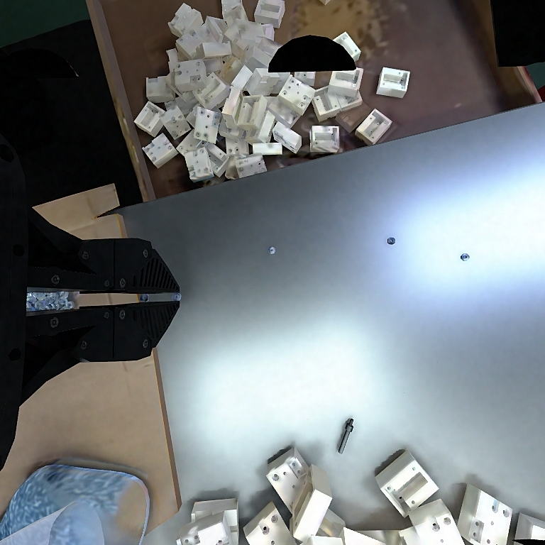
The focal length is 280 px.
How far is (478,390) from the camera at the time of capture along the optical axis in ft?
0.741

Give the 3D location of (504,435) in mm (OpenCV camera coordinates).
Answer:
(188, 131, 222)

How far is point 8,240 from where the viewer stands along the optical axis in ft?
0.208

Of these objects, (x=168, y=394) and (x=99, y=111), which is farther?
(x=99, y=111)

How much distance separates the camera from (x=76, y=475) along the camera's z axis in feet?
0.695

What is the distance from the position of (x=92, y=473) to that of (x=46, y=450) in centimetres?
5.0

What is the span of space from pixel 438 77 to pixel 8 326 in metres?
0.493

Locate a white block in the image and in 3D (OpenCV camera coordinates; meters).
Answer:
[160, 150], at (-0.146, -0.160, 0.359)

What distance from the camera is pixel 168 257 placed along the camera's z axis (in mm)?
245

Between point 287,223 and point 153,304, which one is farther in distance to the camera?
point 287,223

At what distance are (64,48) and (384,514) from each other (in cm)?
113.2

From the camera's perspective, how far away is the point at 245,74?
321mm

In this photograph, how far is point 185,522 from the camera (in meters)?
0.227

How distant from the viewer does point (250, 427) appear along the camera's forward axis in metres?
0.231

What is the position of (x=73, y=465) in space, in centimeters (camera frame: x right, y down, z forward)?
(-16.4, 15.8, 22.7)

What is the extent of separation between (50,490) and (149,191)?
298mm

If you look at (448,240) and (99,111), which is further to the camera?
(99,111)

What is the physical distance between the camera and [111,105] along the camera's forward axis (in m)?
0.711
